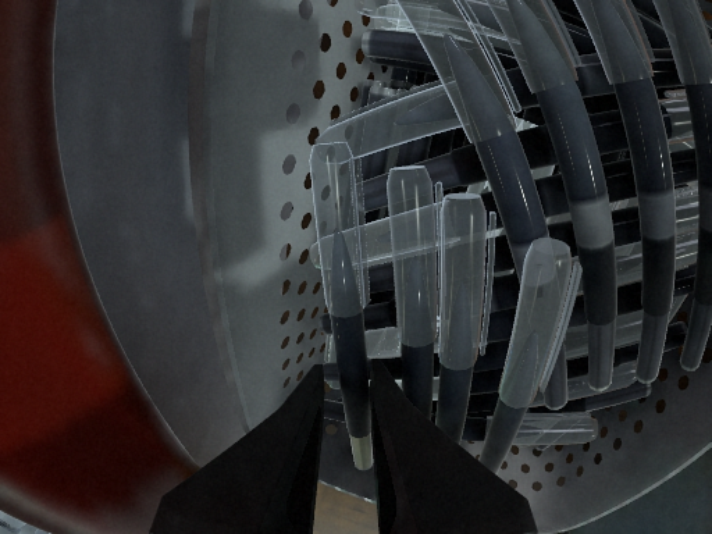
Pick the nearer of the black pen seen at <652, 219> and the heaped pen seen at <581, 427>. The black pen is closest.
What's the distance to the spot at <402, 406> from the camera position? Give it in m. 0.070 m from the camera.
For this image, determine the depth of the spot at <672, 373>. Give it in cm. I'd estimate 7.0 cm.
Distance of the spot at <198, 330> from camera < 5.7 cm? no
